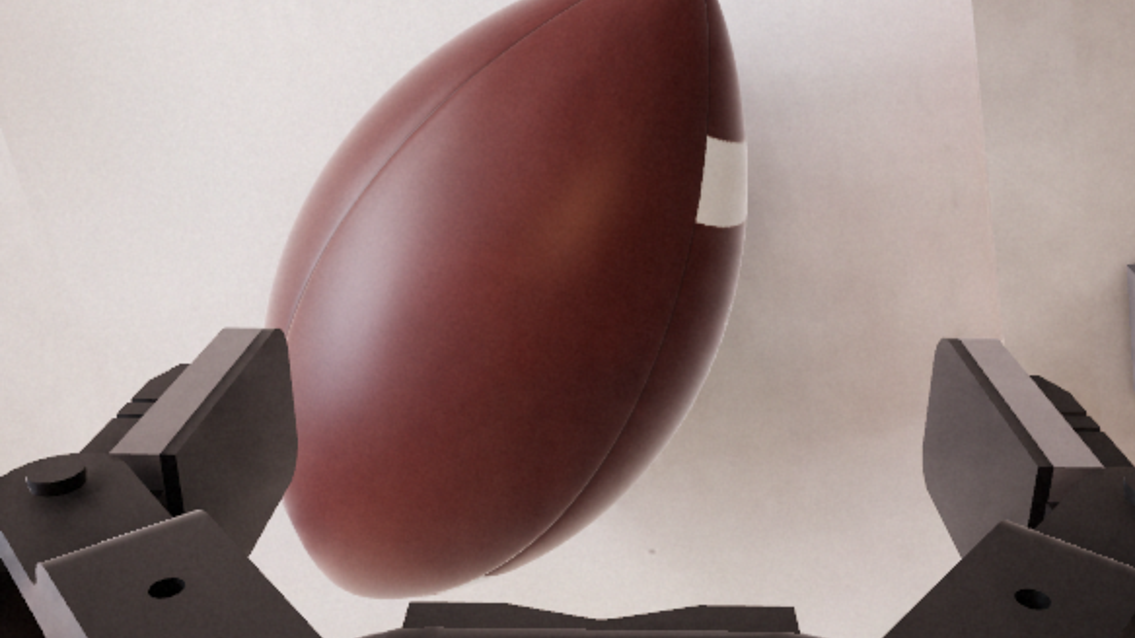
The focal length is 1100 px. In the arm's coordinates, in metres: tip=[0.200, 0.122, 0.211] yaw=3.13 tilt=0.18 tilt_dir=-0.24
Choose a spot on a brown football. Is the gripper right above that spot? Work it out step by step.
Brown football: pixel (460, 347)
Spot straight below the gripper: (732, 142)
Offset right in the picture ≈ -0.068 m
Offset up in the picture ≈ -0.052 m
Picture right, in the arm's axes = (cos(yaw), sin(yaw)) = (cos(3.13), sin(3.13)) = (-1.000, 0.012)
Picture up, in the arm's axes = (-sin(yaw), cos(yaw)) = (-0.012, -1.000)
Move = offset right × picture right + offset up × picture up = -0.068 × (-1.000, 0.012) + (-0.052) × (-0.012, -1.000) = (0.069, 0.051) m
New position = tip + move = (0.200, 0.122) + (0.069, 0.051) = (0.269, 0.173) m
Length of the move = √(0.069² + 0.051²) = 0.086 m
Lined up (within 0.02 m)? 0.086 ≥ 0.02, so no
